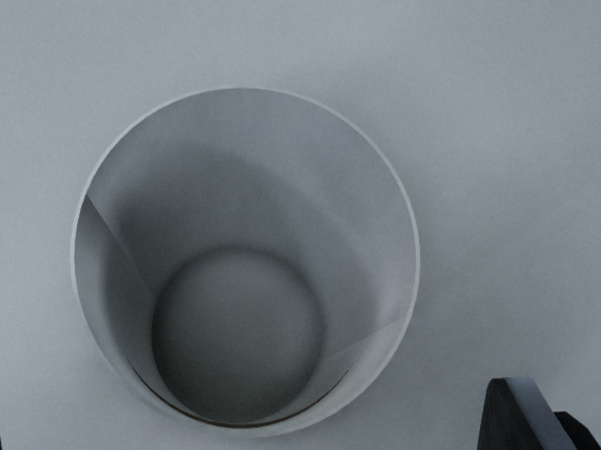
**How far from the tips of my gripper is the coffee cup near 286,214? Measure in cm. Round it.**
~9 cm.

**I'm teleoperating. How do I nudge the gripper in its own frame to get to the spot at pixel 344,79? Measure in cm. Round it.**
Right 3 cm, up 3 cm and forward 15 cm.

**In the approach direction, what's the distance between the fingertips and the spot at pixel 566,310? Measure in cm. Round it.**
~10 cm.

**Is the spot at pixel 566,310 left or right of the gripper, and by how much? Measure in cm. Round it.**
Right 10 cm.

